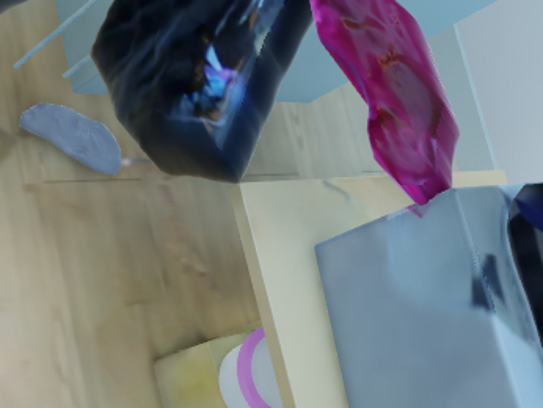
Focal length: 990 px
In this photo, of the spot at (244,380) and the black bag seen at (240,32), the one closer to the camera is the black bag seen at (240,32).
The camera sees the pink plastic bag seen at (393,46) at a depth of 36 in.
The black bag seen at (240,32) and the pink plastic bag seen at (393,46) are 6 in apart.
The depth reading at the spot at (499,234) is 37 in.
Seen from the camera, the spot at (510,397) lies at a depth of 35 in.
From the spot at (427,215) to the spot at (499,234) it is 3 in.
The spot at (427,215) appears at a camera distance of 37 in.
